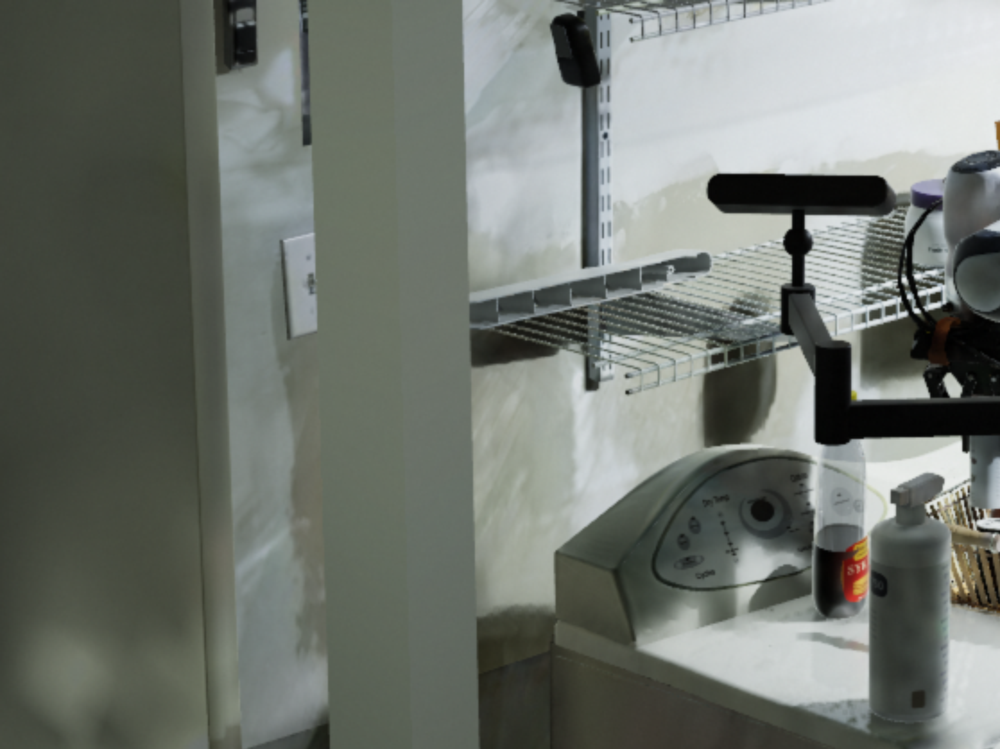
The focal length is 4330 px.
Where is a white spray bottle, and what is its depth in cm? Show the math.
Pixel: (900, 572)
Edge pixels: (910, 525), (910, 722)
Span in pixels = 722 - 525 = 197 px
True span ≈ 20.6 cm
Depth = focal length * true span / span in pixels = 4330 * 20.6 / 197 = 452.8 cm
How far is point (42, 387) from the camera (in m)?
3.66
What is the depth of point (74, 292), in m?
3.61
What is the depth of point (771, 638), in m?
4.71
